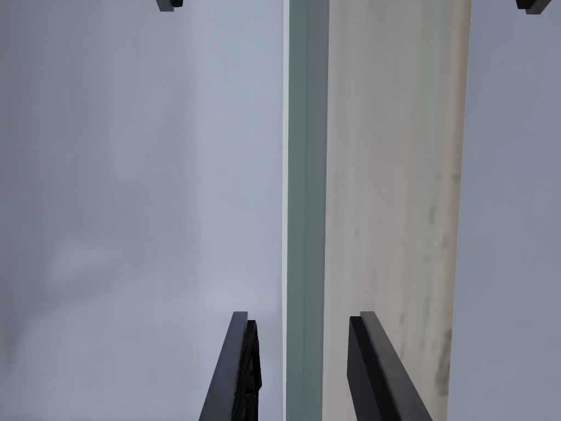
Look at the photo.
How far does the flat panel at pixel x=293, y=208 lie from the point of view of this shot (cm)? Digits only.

9.8

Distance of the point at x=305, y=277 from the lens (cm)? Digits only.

10.0

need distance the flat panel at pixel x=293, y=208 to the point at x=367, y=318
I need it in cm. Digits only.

3.6

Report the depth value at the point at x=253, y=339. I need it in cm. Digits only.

10.2

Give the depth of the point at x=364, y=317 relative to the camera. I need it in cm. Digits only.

11.0

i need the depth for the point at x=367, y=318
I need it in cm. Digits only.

10.9

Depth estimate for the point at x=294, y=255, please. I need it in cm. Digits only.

9.9

